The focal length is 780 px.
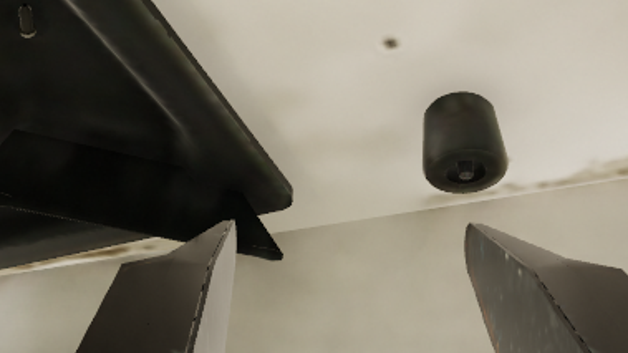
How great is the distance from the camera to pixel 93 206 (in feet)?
0.652

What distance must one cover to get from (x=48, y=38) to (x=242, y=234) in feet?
0.235

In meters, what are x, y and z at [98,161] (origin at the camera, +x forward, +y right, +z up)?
(0.206, -0.058, 0.004)

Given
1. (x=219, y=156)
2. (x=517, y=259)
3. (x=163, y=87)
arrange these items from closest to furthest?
(x=517, y=259), (x=163, y=87), (x=219, y=156)

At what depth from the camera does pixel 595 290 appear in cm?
9.4

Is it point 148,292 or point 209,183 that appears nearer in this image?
point 148,292

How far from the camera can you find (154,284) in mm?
94

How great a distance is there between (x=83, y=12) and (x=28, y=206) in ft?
0.185

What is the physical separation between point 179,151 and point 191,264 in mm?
117

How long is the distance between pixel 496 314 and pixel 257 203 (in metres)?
0.117

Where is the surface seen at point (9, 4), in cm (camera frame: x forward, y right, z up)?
(17.2, -6.9, 3.9)

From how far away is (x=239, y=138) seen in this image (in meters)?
0.198

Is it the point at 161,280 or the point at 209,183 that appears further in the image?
the point at 209,183

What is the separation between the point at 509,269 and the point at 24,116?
5.63 inches

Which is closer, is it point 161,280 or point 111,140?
point 161,280

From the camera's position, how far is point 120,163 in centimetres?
20.8

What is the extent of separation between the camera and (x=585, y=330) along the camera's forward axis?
8.5 centimetres

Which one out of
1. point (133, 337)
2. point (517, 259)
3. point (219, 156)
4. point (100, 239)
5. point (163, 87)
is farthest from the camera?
point (100, 239)

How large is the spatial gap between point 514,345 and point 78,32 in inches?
4.85

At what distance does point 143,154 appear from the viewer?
220mm

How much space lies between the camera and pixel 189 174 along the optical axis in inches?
8.45

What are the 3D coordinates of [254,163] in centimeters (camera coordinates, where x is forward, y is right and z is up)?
(20.7, -1.6, 0.4)

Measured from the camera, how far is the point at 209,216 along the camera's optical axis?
0.690 ft
